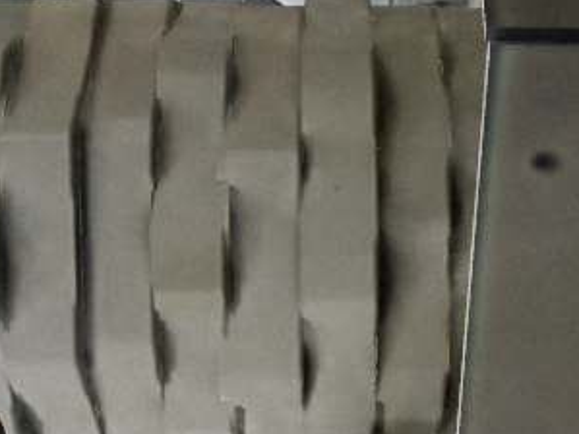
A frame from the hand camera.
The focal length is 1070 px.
In this image, the depth of the spot at pixel x=182, y=390 is roughly 28.4 in.
The spot at pixel x=299, y=14 is more remote from the camera than the spot at pixel x=578, y=276 by 24.1 in.
The depth of the spot at pixel x=343, y=173 is 27.7 in.
Taking depth into account, the spot at pixel x=146, y=264 and the spot at pixel x=171, y=212 are 1.6 in apart.
The Euclidean distance from the spot at pixel x=452, y=372 to the spot at pixel x=578, y=276 measures 22.7 in.
The spot at pixel x=343, y=173 and the spot at pixel x=299, y=14 are 5.7 in apart.
